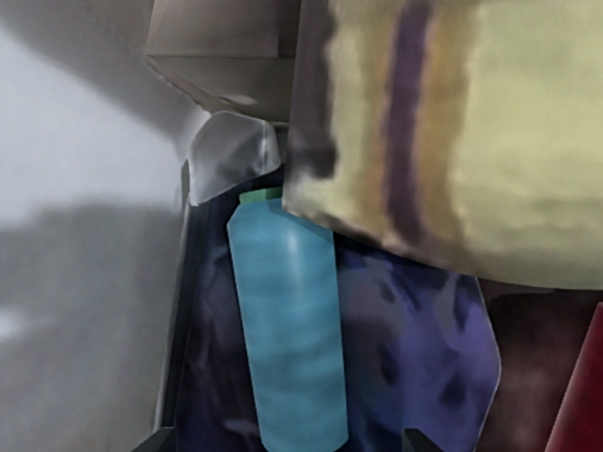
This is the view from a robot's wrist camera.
From the camera's point of view, is the blue thread spool at 275,271 more than 30cm away? Write 1 for yes and 0 for no.
0
From this vantage point, how far off is point 485,194?
9.1cm
Check whether the distance from the camera to point 56,380 is below 25cm. Write 1 for yes and 0 for no.
1
